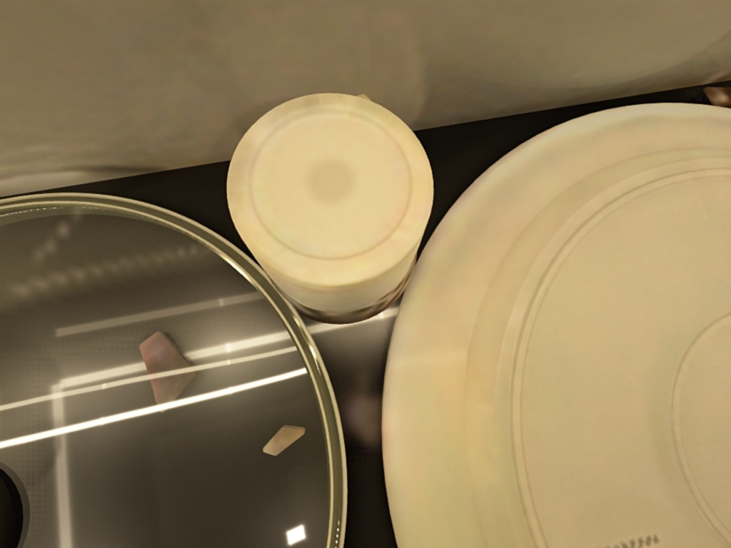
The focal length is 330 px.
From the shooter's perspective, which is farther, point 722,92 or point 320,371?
point 722,92

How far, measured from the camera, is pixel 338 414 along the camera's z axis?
127 mm

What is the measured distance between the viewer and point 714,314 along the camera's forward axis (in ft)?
0.431

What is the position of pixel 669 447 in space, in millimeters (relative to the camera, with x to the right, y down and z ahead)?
(112, 64, 121)

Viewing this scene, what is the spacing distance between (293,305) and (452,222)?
79 mm

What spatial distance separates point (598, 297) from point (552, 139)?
80mm

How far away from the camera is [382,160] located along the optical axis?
0.090m

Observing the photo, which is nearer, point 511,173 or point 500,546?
point 500,546

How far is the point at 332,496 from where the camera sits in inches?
4.70

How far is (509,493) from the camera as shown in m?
0.116

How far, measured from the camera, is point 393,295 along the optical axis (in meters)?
0.136

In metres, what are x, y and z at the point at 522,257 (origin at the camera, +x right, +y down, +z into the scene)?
(0.065, -0.007, 0.136)

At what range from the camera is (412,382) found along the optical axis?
133mm

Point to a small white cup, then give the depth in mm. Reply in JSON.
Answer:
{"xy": [340, 171], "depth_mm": 89}

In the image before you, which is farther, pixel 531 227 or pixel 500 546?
pixel 531 227

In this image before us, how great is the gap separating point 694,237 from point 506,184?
0.258ft

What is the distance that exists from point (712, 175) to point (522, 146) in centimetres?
7.9

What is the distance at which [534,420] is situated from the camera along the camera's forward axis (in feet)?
0.395
